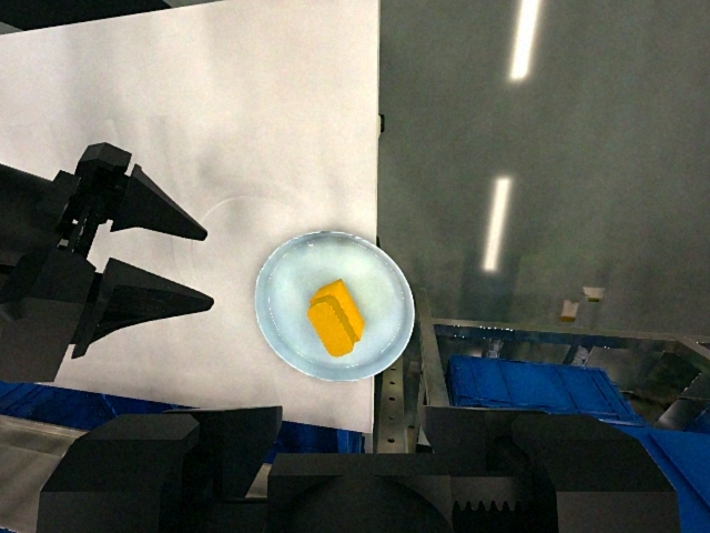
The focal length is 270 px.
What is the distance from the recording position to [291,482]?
71 mm

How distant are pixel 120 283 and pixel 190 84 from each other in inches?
9.67

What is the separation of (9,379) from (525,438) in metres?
0.224

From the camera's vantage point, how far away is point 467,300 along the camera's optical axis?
109.1cm

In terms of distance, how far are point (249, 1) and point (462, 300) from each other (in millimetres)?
1057

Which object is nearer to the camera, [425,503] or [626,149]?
[425,503]

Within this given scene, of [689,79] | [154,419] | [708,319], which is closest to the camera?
[154,419]

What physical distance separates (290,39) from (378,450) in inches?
23.41

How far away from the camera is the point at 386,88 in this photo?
0.907 meters

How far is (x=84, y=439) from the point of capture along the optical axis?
82mm

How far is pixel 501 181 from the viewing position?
3.101 ft

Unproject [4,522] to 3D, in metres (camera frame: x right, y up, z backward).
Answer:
(-0.367, -0.267, -0.271)

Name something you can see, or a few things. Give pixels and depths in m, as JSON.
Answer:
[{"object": "light blue plate", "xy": [368, 277], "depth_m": 0.309}, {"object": "yellow block", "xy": [338, 305], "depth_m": 0.277}]

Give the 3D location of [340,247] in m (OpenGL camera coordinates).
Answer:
(-0.018, 0.021, -0.304)

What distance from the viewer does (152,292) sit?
16.3cm

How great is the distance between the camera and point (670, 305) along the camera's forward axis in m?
0.992

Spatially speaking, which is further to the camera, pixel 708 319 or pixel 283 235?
pixel 708 319

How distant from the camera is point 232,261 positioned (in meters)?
0.335
